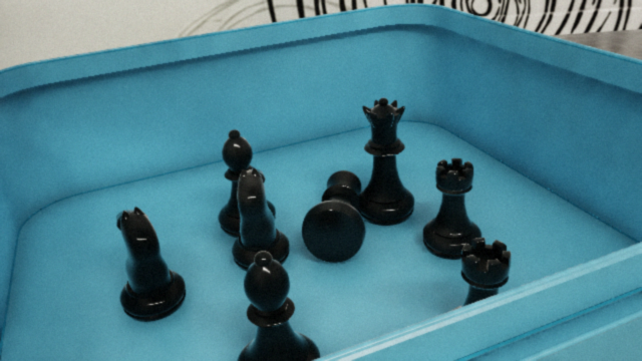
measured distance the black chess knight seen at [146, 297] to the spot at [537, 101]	14.4 centimeters
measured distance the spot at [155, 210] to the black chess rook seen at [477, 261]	13.2 centimeters
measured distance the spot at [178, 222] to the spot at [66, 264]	3.9 centimeters
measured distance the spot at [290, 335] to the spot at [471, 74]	14.5 centimeters
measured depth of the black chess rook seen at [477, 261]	12.4 centimeters
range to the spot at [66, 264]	18.4 centimeters
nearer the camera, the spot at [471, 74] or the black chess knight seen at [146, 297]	the black chess knight seen at [146, 297]
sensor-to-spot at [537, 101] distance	19.6 centimeters
